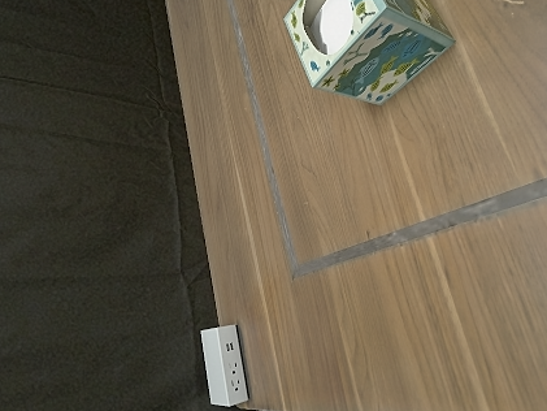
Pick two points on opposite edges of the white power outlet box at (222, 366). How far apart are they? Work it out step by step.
Actual span ≈ 7.9 cm
Endpoints: (206, 369), (244, 363)
Span in pixels = √((244 - 206)² + (369 - 363)²) = 38 px
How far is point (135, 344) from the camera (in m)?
0.739
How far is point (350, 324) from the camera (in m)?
0.562
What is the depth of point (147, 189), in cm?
86.1
